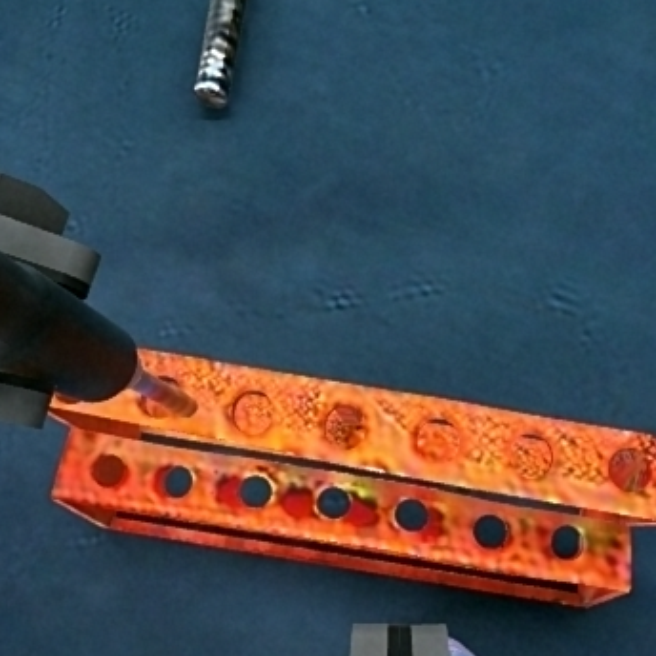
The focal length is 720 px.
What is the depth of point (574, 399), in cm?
28.2
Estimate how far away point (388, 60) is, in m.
0.326
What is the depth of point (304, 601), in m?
0.265
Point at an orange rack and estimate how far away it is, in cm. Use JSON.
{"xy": [506, 464], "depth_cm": 19.0}
